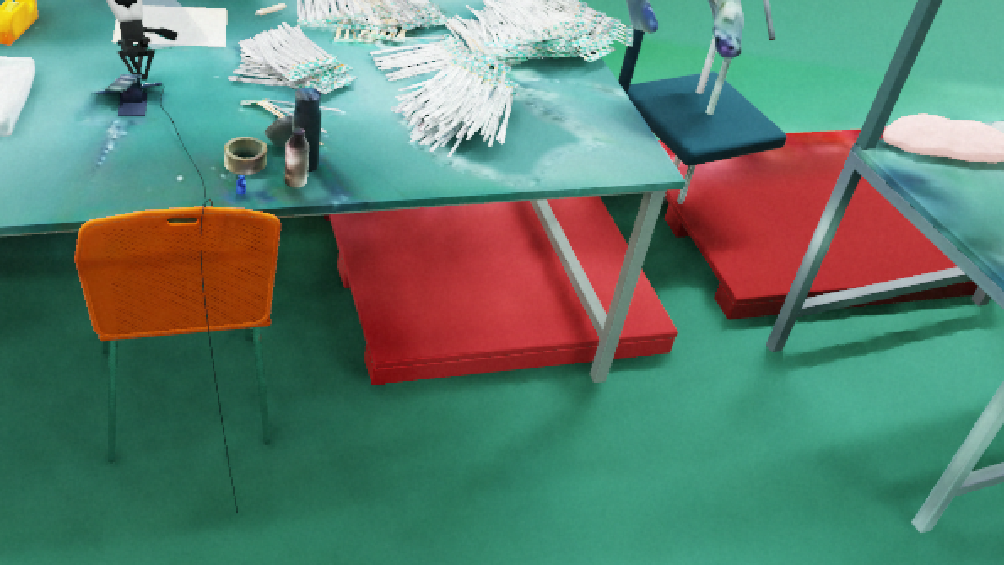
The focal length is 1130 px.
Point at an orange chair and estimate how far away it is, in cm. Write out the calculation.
Position in the image: (115, 255)
Opposite edges: (99, 340), (269, 319)
Span in pixels = √((269 - 99)² + (340 - 319)²) = 171 px
Actual span ≈ 40.5 cm
Depth = focal length · actual span / span in pixels = 1130 · 40.5 / 171 = 267.6 cm
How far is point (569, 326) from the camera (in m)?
3.407
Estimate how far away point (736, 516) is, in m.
3.053
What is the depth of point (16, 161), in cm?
261.4
